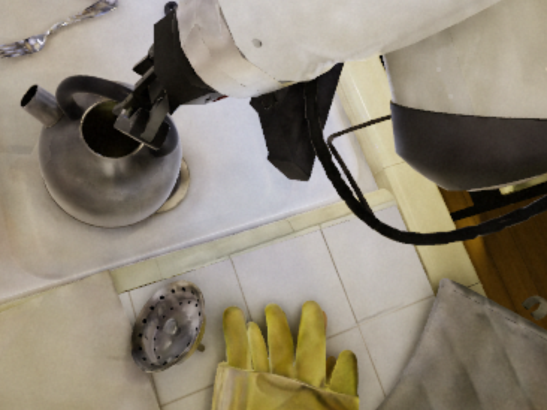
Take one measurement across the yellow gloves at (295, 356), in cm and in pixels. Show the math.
Actual size: about 12.6 cm
Edges: (227, 356), (355, 356)
Apparent size = 355 - 227 = 128 px
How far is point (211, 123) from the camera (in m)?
0.718
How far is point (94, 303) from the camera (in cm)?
43.0
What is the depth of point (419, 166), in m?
0.259
